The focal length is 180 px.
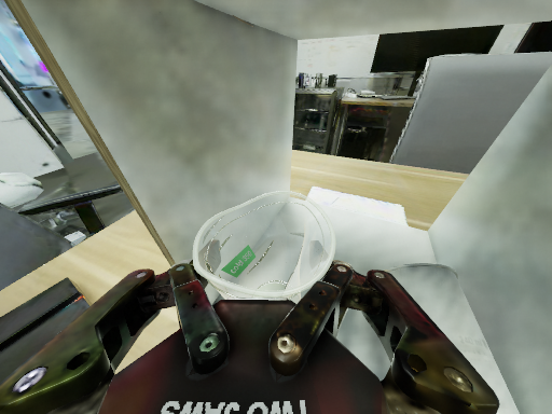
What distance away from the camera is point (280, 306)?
7.9 centimetres

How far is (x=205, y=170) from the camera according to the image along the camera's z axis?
163 mm

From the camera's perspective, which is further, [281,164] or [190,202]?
[281,164]

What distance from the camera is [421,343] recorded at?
0.061 meters

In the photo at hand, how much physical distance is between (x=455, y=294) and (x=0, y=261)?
2.896 ft

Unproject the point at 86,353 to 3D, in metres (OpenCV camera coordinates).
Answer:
(-0.063, 0.048, 0.058)

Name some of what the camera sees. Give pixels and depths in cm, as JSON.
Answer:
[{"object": "clear cup", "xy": [214, 260], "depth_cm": 12.4}]

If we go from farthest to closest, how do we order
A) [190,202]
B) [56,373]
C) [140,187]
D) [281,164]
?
[281,164]
[190,202]
[140,187]
[56,373]

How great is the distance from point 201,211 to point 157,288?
87 mm

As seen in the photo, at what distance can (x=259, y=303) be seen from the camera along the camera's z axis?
0.081m

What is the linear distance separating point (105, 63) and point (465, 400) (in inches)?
7.32

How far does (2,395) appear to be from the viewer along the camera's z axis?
4.7 centimetres

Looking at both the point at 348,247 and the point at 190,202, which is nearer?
the point at 190,202

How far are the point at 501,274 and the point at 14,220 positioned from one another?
40.01 inches

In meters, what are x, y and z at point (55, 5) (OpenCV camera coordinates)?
(-0.087, -0.080, 0.070)

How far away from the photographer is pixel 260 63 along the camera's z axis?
0.195 meters

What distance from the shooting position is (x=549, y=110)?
174 mm

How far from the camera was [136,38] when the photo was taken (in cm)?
9.4
